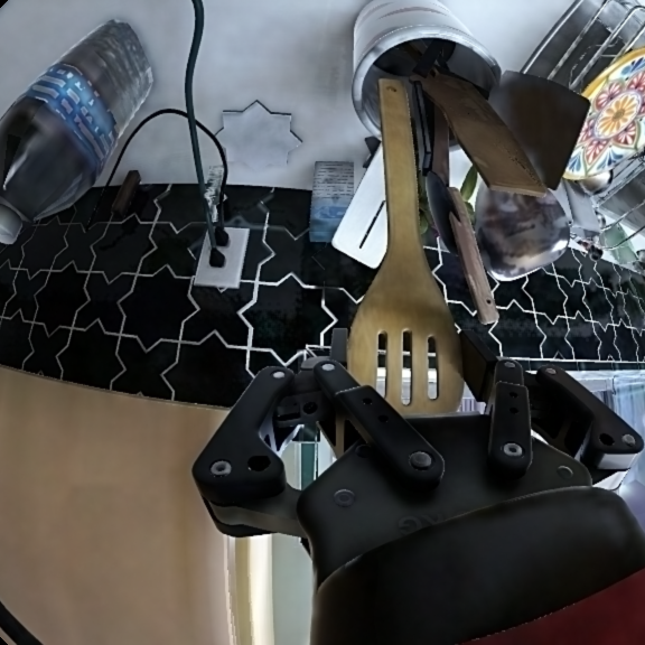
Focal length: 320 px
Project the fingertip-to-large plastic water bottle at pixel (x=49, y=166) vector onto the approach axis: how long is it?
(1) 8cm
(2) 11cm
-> 1
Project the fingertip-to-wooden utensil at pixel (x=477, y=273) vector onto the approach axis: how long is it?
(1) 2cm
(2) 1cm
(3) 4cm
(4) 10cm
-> 4
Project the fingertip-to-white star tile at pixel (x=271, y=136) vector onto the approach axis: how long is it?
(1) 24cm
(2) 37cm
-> 2
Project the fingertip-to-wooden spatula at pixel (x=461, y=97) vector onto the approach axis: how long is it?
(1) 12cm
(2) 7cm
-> 1
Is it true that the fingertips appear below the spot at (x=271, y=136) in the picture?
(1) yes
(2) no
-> 1
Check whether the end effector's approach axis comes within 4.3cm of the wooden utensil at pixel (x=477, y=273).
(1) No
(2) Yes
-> 1
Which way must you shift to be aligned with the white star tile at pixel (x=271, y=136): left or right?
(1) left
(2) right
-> 1
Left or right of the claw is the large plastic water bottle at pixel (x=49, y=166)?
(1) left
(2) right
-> 1
